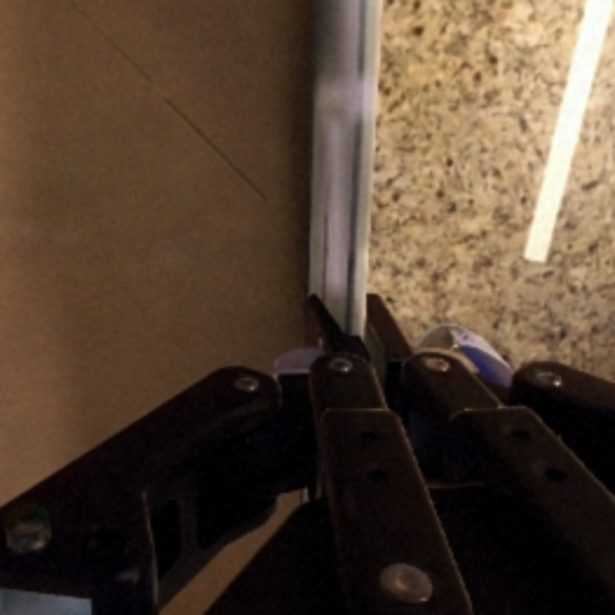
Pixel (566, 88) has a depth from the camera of 492 mm.
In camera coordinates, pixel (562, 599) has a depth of 83 mm.
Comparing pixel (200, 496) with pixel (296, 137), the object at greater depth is pixel (296, 137).
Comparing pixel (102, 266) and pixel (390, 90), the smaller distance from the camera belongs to pixel (102, 266).
